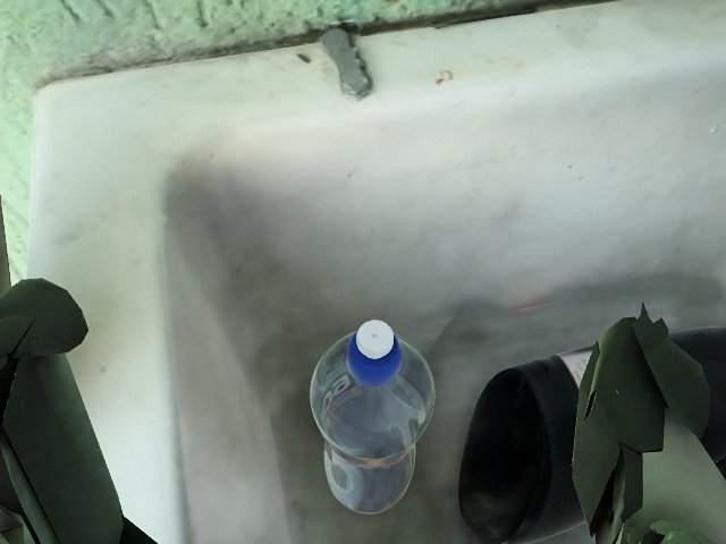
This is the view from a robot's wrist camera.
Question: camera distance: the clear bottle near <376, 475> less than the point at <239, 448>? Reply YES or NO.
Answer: NO

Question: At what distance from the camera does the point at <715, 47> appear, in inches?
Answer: approximately 12.5 inches

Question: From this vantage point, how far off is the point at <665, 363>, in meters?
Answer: approximately 0.107 meters

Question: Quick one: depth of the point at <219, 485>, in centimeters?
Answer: approximately 27.2 centimeters

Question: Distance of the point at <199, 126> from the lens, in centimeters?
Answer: approximately 28.8 centimeters

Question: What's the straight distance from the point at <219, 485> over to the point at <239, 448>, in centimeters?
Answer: approximately 6.7 centimeters

